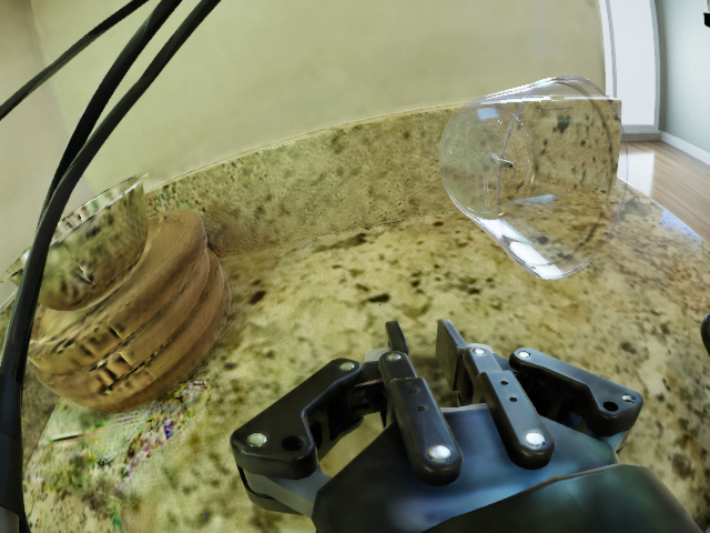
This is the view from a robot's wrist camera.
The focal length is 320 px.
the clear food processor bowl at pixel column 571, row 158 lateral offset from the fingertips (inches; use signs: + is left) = -6.0
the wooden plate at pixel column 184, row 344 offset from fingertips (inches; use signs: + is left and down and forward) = (+5.8, +0.8, +0.7)
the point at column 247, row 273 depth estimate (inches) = 11.8
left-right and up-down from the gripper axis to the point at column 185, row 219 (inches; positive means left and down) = (+6.8, -2.3)
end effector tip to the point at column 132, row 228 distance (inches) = 7.3
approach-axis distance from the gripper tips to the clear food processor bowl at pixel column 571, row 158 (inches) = 3.3
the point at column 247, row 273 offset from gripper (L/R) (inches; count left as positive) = +5.4
